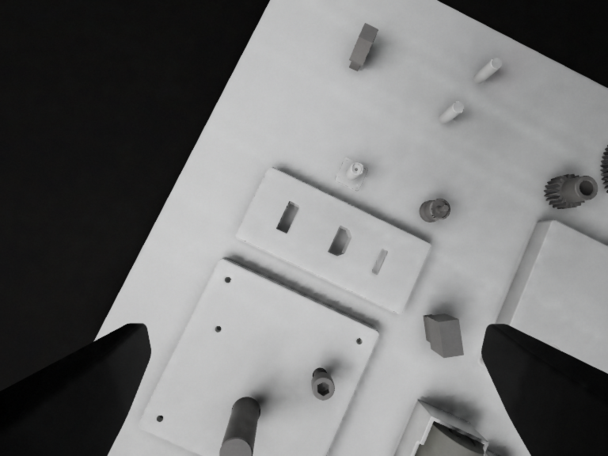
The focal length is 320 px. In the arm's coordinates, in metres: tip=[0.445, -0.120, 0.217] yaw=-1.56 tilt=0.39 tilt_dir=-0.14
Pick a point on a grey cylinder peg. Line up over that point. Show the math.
Grey cylinder peg: pixel (244, 435)
Spot straight below the gripper: (296, 283)
Error right in the image ≈ -0.027 m
Error up in the image ≈ -0.068 m
Image right, in the arm's axes = (cos(yaw), sin(yaw)) = (cos(-1.56), sin(-1.56)) = (0.011, -1.000)
Image up, in the arm's axes = (-sin(yaw), cos(yaw)) = (1.000, 0.011)
Move = error right · image right + error up · image up = -0.027 · (0.011, -1.000) + (-0.068) · (1.000, 0.011) = (-0.068, 0.026) m
Target = tip + move = (0.445, -0.120) + (-0.068, 0.026) = (0.377, -0.094) m
Distance to move = √((-0.068)² + 0.026²) = 0.073 m
Lined up before the move (within 0.02 m)? 0.073 ≥ 0.02, so no
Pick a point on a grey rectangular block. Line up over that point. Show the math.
Grey rectangular block: pixel (446, 328)
Spot straight below the gripper: (296, 283)
Error right in the image ≈ 0.087 m
Error up in the image ≈ -0.023 m
Image right, in the arm's axes = (cos(yaw), sin(yaw)) = (cos(-1.56), sin(-1.56)) = (0.011, -1.000)
Image up, in the arm's axes = (-sin(yaw), cos(yaw)) = (1.000, 0.011)
Move = error right · image right + error up · image up = 0.087 · (0.011, -1.000) + (-0.023) · (1.000, 0.011) = (-0.022, -0.087) m
Target = tip + move = (0.445, -0.120) + (-0.022, -0.087) = (0.423, -0.207) m
Distance to move = √((-0.022)² + (-0.087)²) = 0.090 m
Lined up before the move (within 0.02 m)? 0.090 ≥ 0.02, so no
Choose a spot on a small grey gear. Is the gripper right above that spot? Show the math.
Small grey gear: pixel (564, 196)
Spot straight below the gripper: (296, 283)
Error right in the image ≈ 0.178 m
Error up in the image ≈ 0.058 m
Image right, in the arm's axes = (cos(yaw), sin(yaw)) = (cos(-1.56), sin(-1.56)) = (0.011, -1.000)
Image up, in the arm's axes = (-sin(yaw), cos(yaw)) = (1.000, 0.011)
Move = error right · image right + error up · image up = 0.178 · (0.011, -1.000) + 0.058 · (1.000, 0.011) = (0.060, -0.177) m
Target = tip + move = (0.445, -0.120) + (0.060, -0.177) = (0.505, -0.297) m
Distance to move = √(0.060² + (-0.177)²) = 0.187 m
Lined up (within 0.02 m)? 0.187 ≥ 0.02, so no
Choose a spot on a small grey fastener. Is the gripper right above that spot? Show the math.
Small grey fastener: pixel (327, 390)
Spot straight below the gripper: (296, 283)
Error right in the image ≈ 0.017 m
Error up in the image ≈ -0.057 m
Image right, in the arm's axes = (cos(yaw), sin(yaw)) = (cos(-1.56), sin(-1.56)) = (0.011, -1.000)
Image up, in the arm's axes = (-sin(yaw), cos(yaw)) = (1.000, 0.011)
Move = error right · image right + error up · image up = 0.017 · (0.011, -1.000) + (-0.057) · (1.000, 0.011) = (-0.057, -0.018) m
Target = tip + move = (0.445, -0.120) + (-0.057, -0.018) = (0.388, -0.138) m
Distance to move = √((-0.057)² + (-0.018)²) = 0.060 m
Lined up (within 0.02 m)? 0.060 ≥ 0.02, so no
